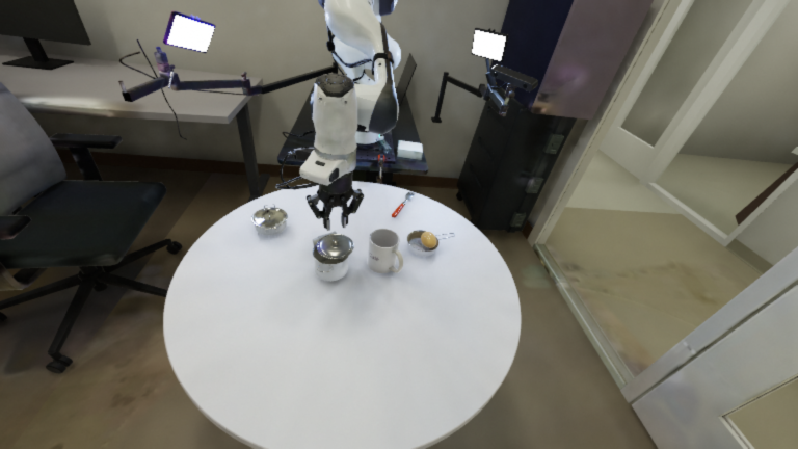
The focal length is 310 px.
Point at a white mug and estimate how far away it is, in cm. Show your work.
Location: (382, 238)
Edge pixels: (384, 228), (384, 273)
Span in pixels = 273 - 228 = 45 px
True span ≈ 12.3 cm
Depth = focal length × true span / span in pixels = 310 × 12.3 / 45 = 84.7 cm
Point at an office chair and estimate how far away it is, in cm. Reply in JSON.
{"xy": [73, 235], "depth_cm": 112.5}
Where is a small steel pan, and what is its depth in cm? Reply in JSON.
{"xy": [413, 241], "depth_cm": 99.7}
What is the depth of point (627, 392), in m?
1.453
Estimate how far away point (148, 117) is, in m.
1.470
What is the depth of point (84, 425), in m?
1.110
